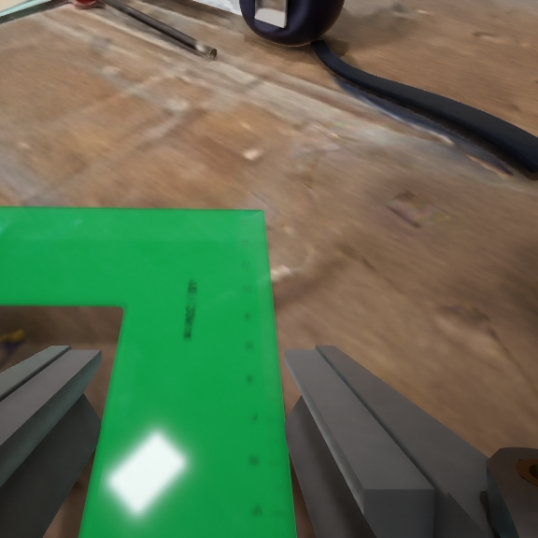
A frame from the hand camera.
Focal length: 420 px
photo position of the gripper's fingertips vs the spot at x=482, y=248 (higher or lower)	lower
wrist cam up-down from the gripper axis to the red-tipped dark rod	183mm up
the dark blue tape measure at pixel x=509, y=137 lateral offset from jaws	138mm right
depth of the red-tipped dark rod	281mm
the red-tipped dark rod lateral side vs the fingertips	left
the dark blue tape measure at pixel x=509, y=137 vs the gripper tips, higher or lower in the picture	higher
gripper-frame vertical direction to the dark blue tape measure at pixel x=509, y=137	up
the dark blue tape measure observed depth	191mm
